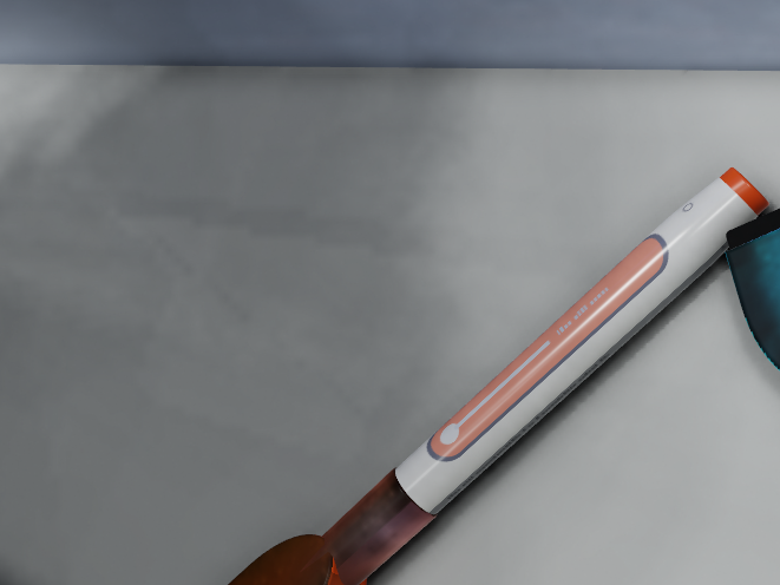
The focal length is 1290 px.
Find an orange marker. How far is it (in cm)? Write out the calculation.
Pixel: (384, 521)
Opposite edges: (336, 564), (751, 184)
Size in pixels = √((751 − 336)² + (564 − 184)²) = 563 px
True size ≈ 9.0 cm
Depth = focal length × true size ÷ size in pixels = 1290 × 9.0 ÷ 563 = 20.6 cm
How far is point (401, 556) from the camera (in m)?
0.221
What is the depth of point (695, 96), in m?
0.221
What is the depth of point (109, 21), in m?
0.324
